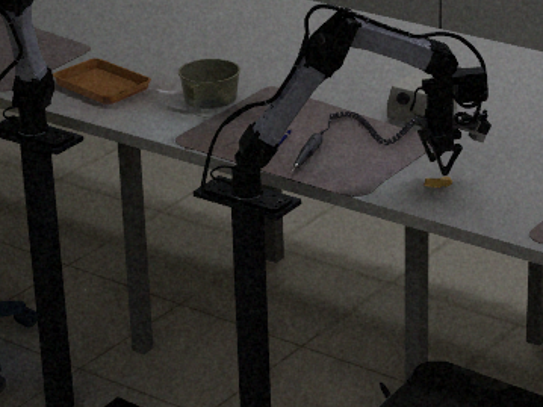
Question: What's the depth of the orange tray at x=115, y=82 in this frame? Reply in plain English.
Answer: Approximately 4.82 m.

Question: What's the depth of the green basket at x=214, y=86 in this frame? Reply in plain English.
Answer: Approximately 4.64 m.

Question: What's the depth of the surface at x=83, y=94 in this frame? Reply in plain English.
Answer: Approximately 4.76 m.

